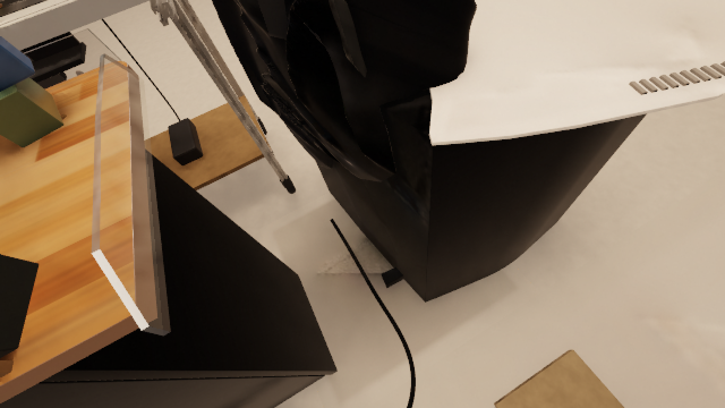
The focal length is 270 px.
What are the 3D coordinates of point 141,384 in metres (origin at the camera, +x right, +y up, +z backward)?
(-0.140, -0.115, -0.174)

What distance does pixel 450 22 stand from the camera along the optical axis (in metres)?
0.202

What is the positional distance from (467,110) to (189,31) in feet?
1.504

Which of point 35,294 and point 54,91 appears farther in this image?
point 54,91

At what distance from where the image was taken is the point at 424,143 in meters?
0.219

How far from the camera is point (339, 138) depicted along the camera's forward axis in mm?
287

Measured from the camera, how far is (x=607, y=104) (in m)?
0.193

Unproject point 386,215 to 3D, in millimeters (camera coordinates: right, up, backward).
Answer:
(38, -19, -430)

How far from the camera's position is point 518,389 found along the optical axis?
491 mm

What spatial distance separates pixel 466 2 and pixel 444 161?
0.371ft

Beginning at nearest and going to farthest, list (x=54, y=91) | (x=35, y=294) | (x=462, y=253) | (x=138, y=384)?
(x=35, y=294)
(x=138, y=384)
(x=54, y=91)
(x=462, y=253)

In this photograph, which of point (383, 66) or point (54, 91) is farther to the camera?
point (54, 91)

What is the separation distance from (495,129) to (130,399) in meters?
0.310

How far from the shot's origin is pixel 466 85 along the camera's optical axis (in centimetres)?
22.6

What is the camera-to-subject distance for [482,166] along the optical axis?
0.255 m

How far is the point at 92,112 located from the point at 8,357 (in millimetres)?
171

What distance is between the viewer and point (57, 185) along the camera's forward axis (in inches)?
6.61

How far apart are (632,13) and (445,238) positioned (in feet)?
0.908

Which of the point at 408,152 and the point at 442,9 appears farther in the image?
the point at 408,152

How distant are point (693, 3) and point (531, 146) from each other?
6.82 inches

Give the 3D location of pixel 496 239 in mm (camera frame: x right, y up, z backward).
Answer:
(214, -57, -436)

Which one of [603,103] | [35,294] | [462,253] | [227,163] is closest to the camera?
[35,294]

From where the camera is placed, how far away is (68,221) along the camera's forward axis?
15.0 cm
